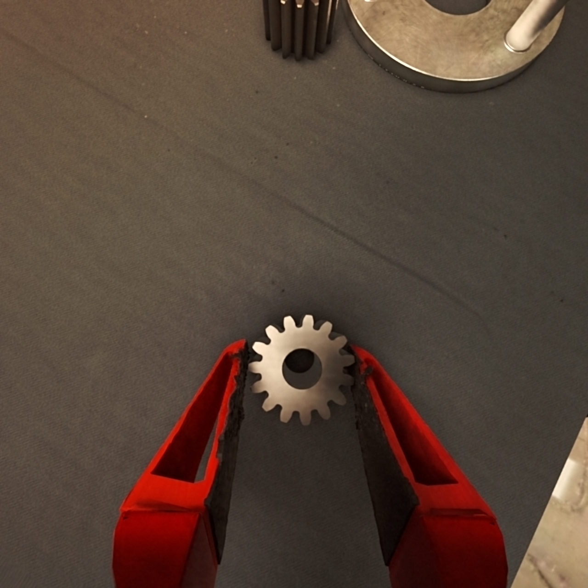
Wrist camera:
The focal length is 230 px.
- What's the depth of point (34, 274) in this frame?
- Point (34, 274) sits about 12.5 centimetres away.
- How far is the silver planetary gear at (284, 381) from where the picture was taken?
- About 8.9 centimetres from the camera.
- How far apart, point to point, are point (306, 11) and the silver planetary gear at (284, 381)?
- About 18.7 centimetres, straight-line.
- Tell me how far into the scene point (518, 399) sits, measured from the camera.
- About 12.4 centimetres from the camera.
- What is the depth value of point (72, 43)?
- Roughly 14.0 centimetres from the viewpoint.
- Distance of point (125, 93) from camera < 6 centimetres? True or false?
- false
